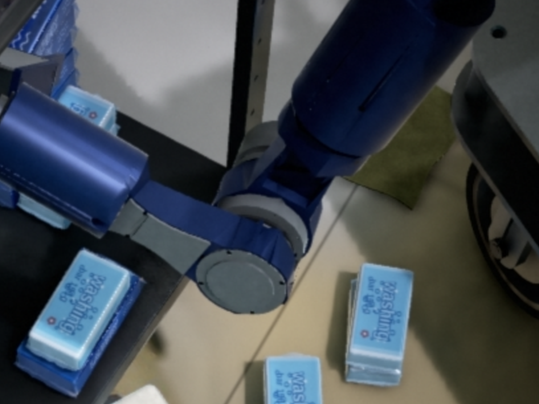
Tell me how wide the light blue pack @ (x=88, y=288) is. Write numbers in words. Fifty-four millimetres.
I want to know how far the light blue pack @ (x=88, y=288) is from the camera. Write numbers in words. One thousand one hundred eighty-nine millimetres.
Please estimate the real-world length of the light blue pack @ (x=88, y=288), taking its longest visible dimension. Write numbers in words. One hundred five millimetres.
